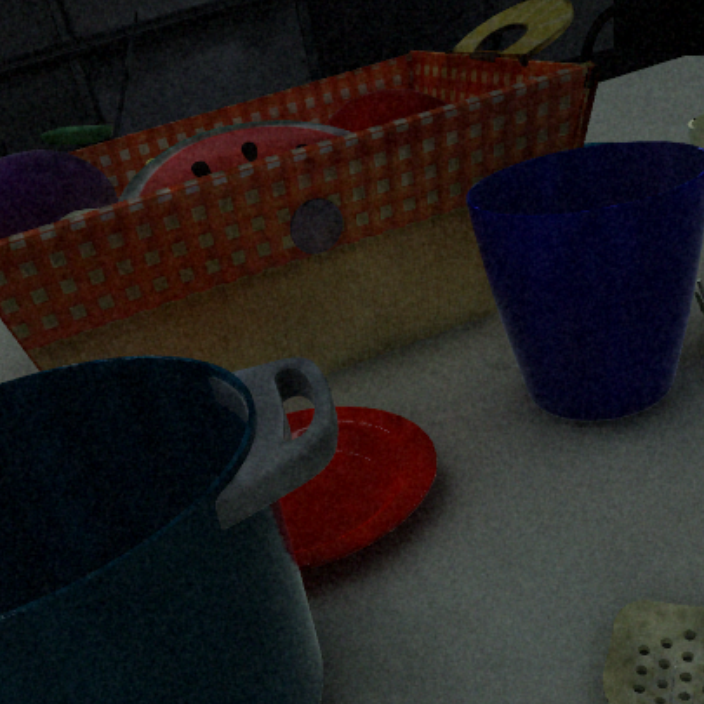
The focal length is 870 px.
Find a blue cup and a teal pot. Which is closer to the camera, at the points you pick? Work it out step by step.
Blue cup: pixel (617, 345), depth: about 28.1 cm
Teal pot: pixel (115, 684), depth: about 15.5 cm
Comparison: 15.5 < 28.1
Answer: teal pot
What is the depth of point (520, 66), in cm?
39.5
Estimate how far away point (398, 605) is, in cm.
24.8
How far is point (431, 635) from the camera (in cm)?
23.5
